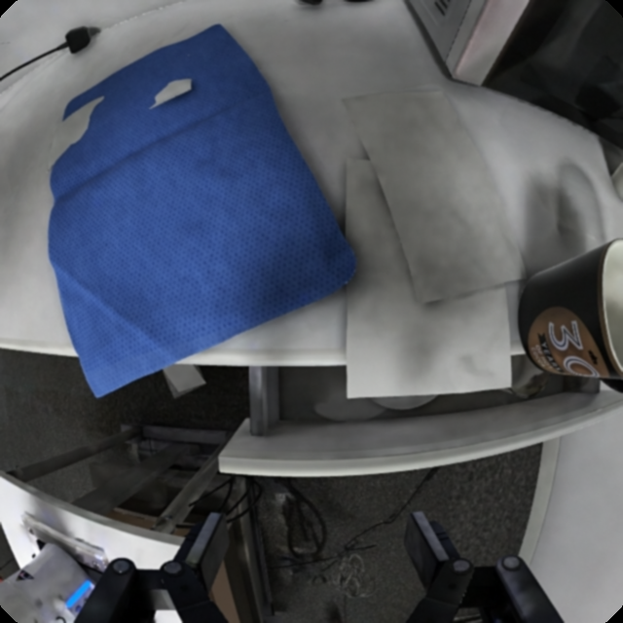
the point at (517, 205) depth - 20.9 cm
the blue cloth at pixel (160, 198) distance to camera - 20.3 cm
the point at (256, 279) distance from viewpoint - 19.2 cm
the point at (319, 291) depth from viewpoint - 19.3 cm
